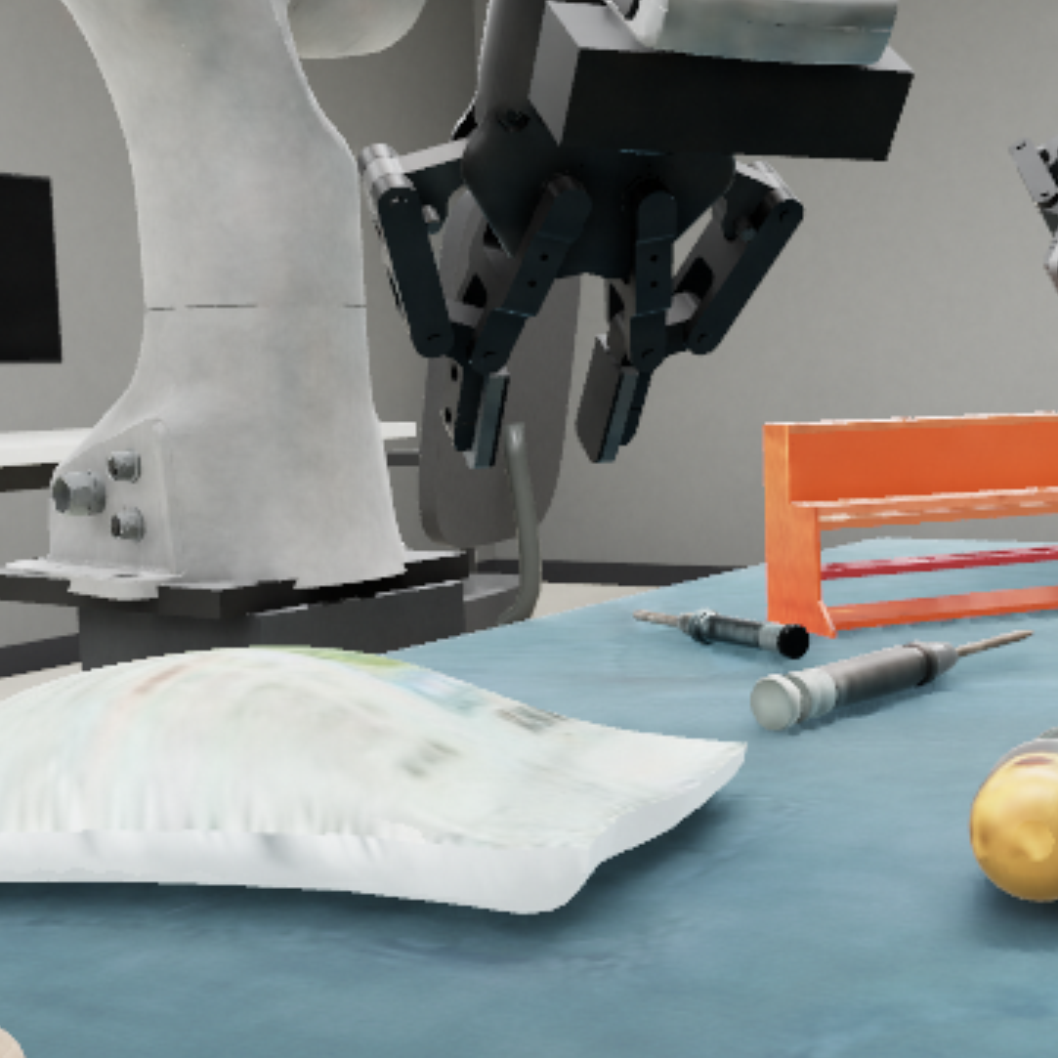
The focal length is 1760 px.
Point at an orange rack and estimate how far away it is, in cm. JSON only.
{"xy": [866, 490], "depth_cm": 75.0}
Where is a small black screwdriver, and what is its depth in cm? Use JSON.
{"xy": [707, 634], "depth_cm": 69.4}
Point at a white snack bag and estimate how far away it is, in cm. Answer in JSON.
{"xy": [235, 751], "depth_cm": 37.2}
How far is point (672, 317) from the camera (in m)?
0.558
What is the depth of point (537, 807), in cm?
36.4
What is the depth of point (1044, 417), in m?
0.787
